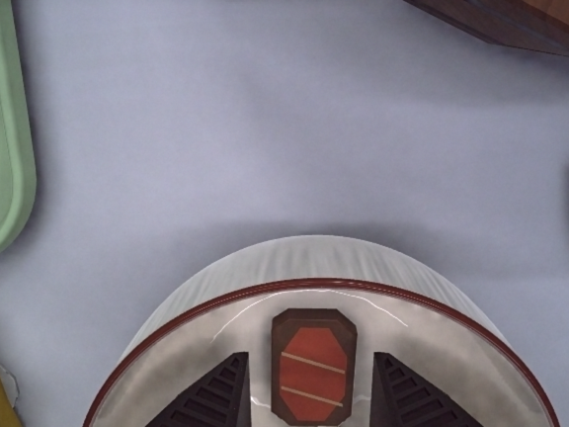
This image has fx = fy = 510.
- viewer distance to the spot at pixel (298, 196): 16.1 cm
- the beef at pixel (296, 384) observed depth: 16.3 cm
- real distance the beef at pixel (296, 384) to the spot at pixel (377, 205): 6.3 cm
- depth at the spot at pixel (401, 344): 16.3 cm
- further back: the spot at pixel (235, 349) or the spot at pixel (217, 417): the spot at pixel (235, 349)
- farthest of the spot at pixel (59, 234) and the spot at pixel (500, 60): the spot at pixel (59, 234)
